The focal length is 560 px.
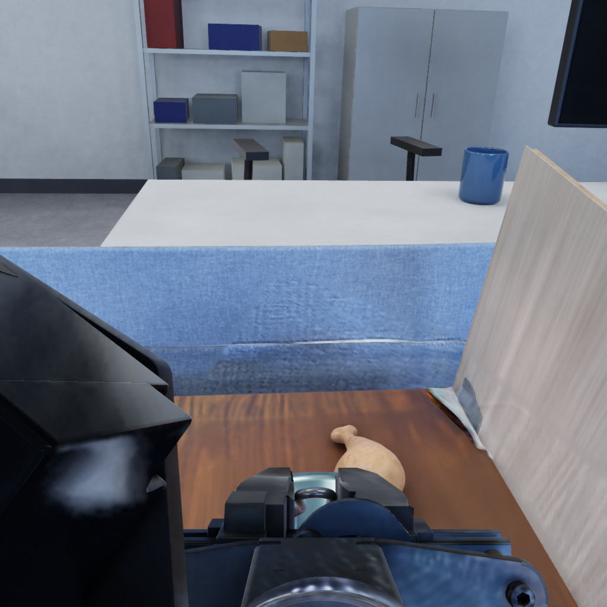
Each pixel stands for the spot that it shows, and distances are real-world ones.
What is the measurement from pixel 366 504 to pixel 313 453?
30.1cm

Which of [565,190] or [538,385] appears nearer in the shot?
[565,190]

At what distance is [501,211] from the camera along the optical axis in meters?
1.016

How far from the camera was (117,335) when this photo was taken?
0.043 m

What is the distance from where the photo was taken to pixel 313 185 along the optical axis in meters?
1.165

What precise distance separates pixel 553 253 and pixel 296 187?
33.52 inches

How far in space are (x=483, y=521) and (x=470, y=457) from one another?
0.064 meters

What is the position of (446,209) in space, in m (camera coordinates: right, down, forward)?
(0.259, -0.170, 1.021)

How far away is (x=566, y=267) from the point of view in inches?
12.72

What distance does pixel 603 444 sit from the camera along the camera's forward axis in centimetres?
29.2

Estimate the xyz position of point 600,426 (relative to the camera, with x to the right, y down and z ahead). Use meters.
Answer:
(0.155, 0.064, 0.294)

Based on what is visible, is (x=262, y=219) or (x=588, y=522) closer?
(x=588, y=522)

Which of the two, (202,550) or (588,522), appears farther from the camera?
(588,522)

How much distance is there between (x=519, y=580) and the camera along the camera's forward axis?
125mm

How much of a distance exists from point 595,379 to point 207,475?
0.854 feet

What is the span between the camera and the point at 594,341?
298 millimetres

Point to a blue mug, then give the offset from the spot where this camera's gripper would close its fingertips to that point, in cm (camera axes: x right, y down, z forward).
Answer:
(480, 191), offset (32.2, -27.5, 85.1)

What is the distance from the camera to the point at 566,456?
32.7 centimetres
